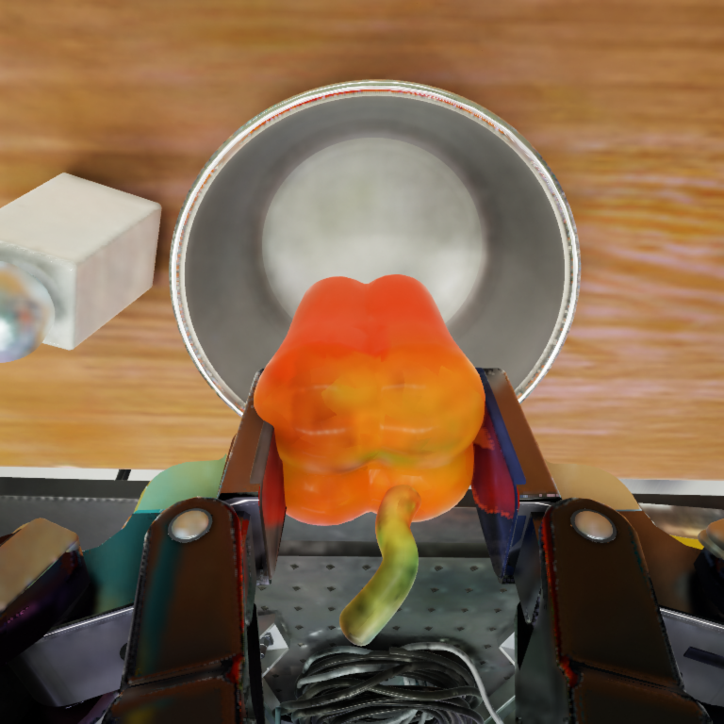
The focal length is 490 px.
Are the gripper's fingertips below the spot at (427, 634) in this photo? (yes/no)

No.

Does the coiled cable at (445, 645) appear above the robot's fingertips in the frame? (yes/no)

No.

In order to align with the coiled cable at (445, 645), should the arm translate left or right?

Right, no doubt.

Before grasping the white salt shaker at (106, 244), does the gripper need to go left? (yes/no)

Yes.

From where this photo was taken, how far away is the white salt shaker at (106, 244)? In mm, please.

That's 143 mm.

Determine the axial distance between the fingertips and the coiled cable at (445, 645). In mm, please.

About 125 mm, forward only.

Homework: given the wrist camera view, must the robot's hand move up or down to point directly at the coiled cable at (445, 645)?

I'd say down.

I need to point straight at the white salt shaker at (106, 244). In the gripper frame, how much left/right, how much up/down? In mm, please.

Shift 79 mm to the left and 20 mm up.

